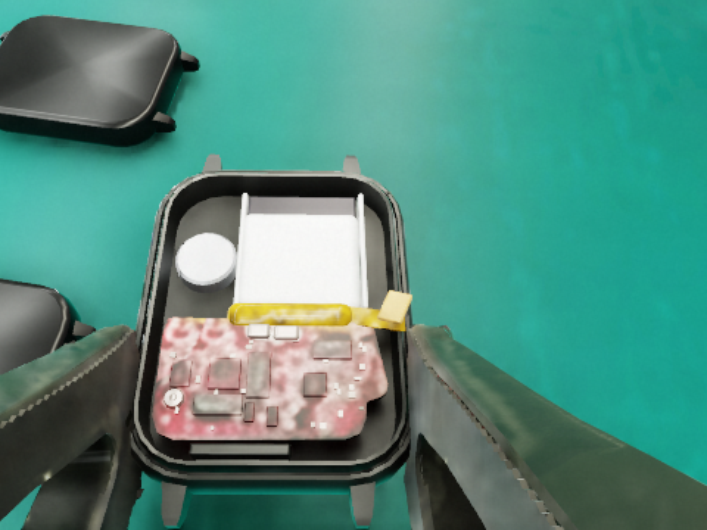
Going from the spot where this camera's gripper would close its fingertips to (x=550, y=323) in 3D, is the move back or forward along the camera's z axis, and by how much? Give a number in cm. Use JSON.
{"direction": "forward", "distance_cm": 5.1}

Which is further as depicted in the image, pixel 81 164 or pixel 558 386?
pixel 81 164

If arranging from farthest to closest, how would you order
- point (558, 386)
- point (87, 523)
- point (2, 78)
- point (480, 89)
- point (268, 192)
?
point (480, 89)
point (2, 78)
point (558, 386)
point (268, 192)
point (87, 523)

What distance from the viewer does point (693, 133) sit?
15.9cm

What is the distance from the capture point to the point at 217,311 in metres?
0.08

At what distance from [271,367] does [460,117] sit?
0.346 ft

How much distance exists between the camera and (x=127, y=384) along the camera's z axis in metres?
0.07

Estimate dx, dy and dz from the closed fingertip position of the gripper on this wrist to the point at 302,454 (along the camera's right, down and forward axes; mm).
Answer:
(4, 10, -4)

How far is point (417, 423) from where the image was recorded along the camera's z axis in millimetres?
66

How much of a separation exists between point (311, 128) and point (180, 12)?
0.06 metres

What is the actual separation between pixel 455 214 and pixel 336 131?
0.04 meters

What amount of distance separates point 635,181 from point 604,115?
0.02m

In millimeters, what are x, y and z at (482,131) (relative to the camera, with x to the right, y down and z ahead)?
(33, -35, 156)

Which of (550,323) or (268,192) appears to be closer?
(268,192)

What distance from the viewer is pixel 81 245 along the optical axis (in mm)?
131

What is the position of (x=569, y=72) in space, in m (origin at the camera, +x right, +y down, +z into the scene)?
(0.060, -0.054, 0.169)

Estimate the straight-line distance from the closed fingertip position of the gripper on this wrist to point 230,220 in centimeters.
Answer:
2.6

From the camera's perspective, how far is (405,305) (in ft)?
0.26

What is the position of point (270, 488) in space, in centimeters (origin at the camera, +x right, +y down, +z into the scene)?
(-1.0, 2.6, 6.9)

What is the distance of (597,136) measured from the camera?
0.16 meters

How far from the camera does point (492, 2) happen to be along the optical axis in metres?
0.18

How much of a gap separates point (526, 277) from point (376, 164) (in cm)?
4.5

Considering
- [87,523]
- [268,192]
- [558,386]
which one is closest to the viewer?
[87,523]

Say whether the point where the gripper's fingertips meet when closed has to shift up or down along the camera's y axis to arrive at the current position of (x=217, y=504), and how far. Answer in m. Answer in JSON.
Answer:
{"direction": "down", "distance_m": 0.030}

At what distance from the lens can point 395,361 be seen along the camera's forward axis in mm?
78

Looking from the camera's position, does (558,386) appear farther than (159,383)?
Yes

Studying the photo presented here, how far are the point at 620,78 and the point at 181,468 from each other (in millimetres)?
157
